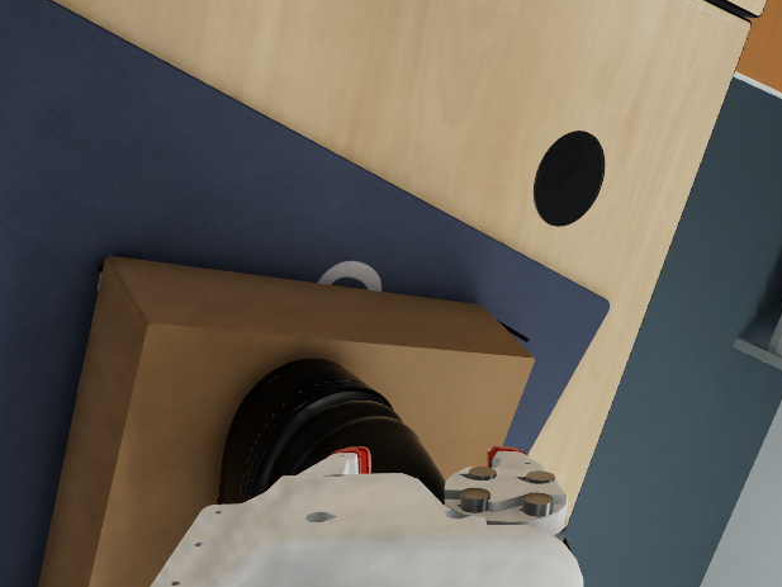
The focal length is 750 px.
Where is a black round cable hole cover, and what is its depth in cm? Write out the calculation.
Pixel: (557, 185)
Edges: (547, 222), (591, 134)
Apparent size = √((591 - 547)² + (222 - 134)²) = 98 px
Physical size ≈ 5.6 cm
Distance from the camera = focal length × physical size / apparent size = 750 × 5.6 / 98 = 42.9 cm
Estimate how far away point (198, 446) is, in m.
0.297
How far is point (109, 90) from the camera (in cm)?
27.8
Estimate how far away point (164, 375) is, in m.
0.277
